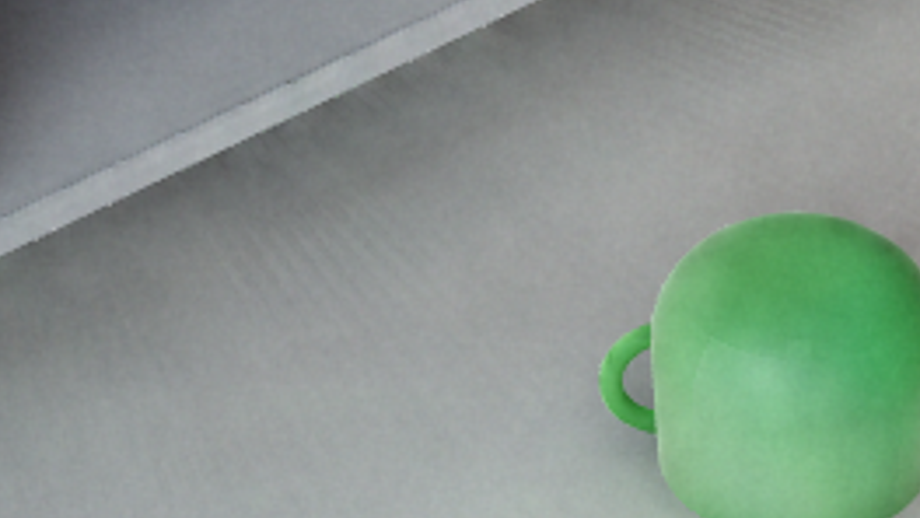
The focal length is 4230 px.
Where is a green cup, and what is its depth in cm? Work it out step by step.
Pixel: (802, 309)
Edges: (694, 510), (899, 249)
Size in pixels = √((899 - 694)² + (510 - 249)²) = 332 px
Real size ≈ 7.0 cm
Distance from the camera = focal length × real size / size in pixels = 4230 × 7.0 / 332 = 89.2 cm
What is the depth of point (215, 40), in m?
0.894
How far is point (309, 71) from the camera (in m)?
0.887
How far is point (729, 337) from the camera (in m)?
0.872
